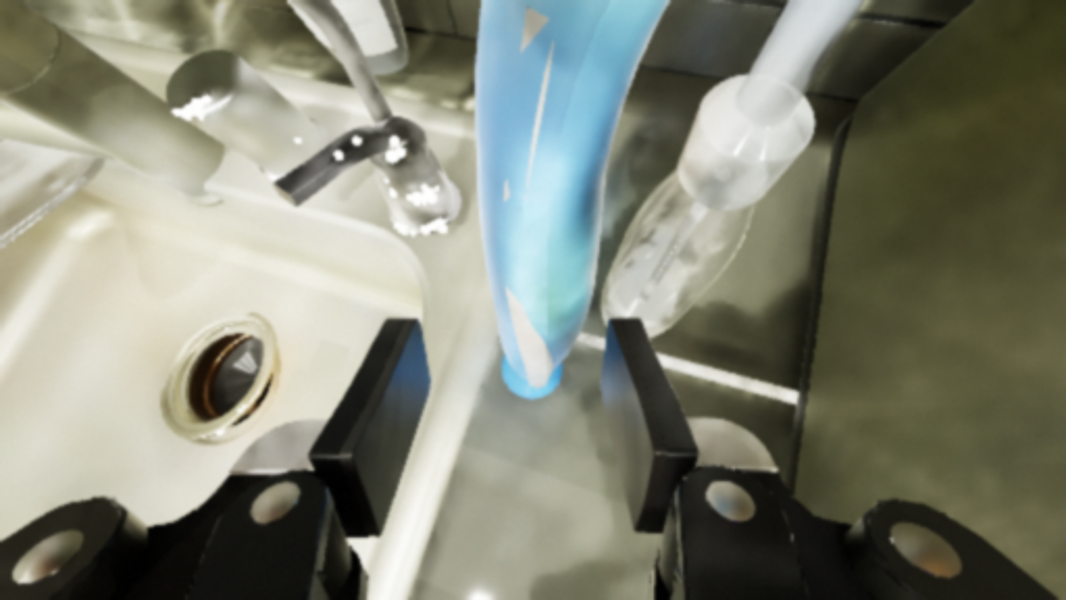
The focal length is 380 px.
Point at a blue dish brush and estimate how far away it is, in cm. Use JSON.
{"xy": [554, 140], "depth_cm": 3.5}
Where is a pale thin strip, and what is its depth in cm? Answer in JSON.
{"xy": [694, 367], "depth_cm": 19.0}
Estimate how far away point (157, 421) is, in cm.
35.3
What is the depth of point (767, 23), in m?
0.205
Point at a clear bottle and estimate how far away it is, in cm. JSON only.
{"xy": [702, 219], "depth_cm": 9.5}
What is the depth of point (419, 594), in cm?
18.0
